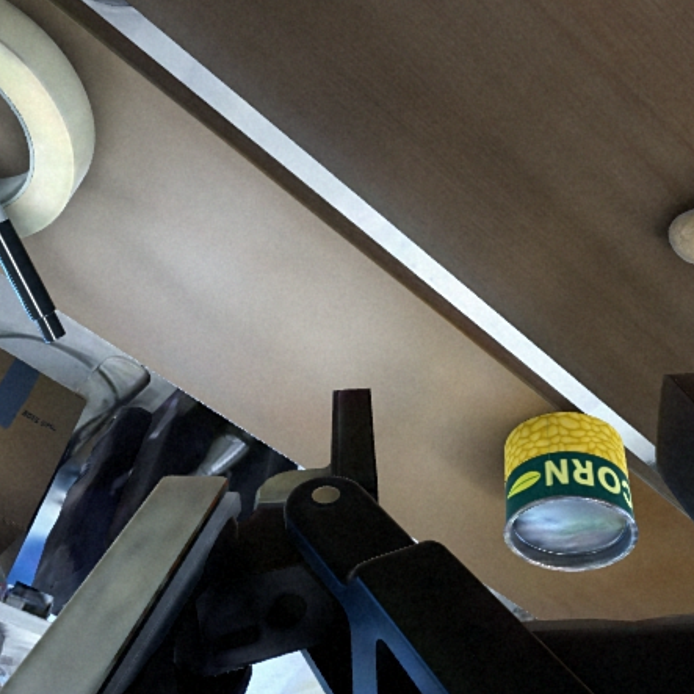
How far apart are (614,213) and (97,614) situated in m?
0.466

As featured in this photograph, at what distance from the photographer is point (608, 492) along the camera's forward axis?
407 mm

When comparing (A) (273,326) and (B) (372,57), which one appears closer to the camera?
(A) (273,326)

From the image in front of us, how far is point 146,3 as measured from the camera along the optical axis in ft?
1.467

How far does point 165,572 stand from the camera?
0.097 meters

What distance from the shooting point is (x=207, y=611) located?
0.112 meters

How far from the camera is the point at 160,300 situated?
1.385 ft

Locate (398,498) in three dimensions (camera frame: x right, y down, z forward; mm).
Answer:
(32, 93, 515)

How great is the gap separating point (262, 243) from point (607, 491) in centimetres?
20.5

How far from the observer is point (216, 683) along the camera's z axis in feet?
0.384

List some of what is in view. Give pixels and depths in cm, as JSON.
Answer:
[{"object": "white tape roll", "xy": [65, 133], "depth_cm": 33.0}, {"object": "corn can", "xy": [569, 525], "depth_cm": 43.0}]

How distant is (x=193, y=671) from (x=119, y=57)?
27.6cm

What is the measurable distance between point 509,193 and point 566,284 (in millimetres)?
81

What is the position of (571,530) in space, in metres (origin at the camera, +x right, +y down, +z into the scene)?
(0.116, 0.095, 0.433)

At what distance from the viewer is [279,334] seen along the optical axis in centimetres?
42.8

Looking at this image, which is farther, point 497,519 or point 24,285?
point 497,519

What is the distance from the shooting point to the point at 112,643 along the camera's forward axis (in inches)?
3.41

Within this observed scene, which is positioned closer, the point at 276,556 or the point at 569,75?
the point at 276,556
